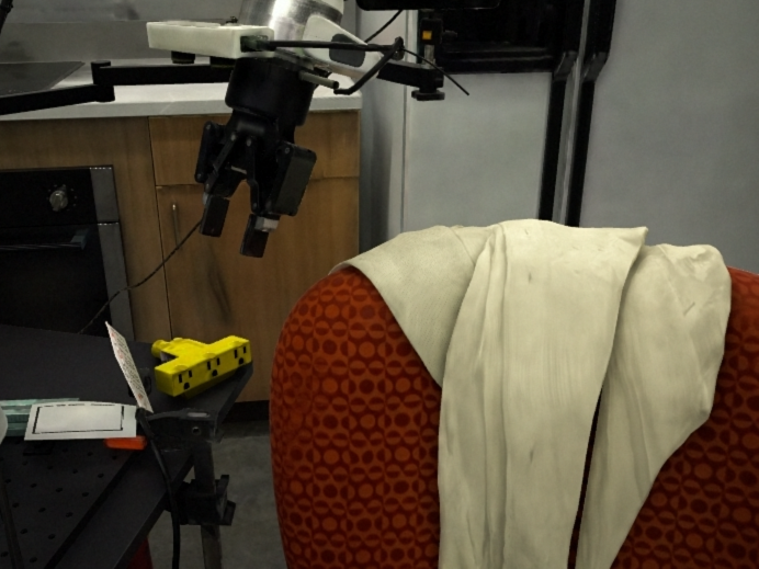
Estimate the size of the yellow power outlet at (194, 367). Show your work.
True size ≈ 9.9 cm
Opposite edges: (154, 370), (242, 365)
Apparent size = √((242 - 154)² + (370 - 365)²) = 88 px
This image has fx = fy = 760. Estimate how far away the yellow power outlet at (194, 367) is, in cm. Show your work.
Distance = focal length × true size / apparent size = 760 × 9.9 / 88 = 85.5 cm
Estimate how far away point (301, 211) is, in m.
1.721
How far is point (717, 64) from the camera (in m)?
1.502
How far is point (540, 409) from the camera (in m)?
0.576
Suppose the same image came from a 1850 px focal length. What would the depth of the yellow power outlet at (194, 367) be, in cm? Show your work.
Distance = focal length × true size / apparent size = 1850 × 9.9 / 88 = 208.1 cm
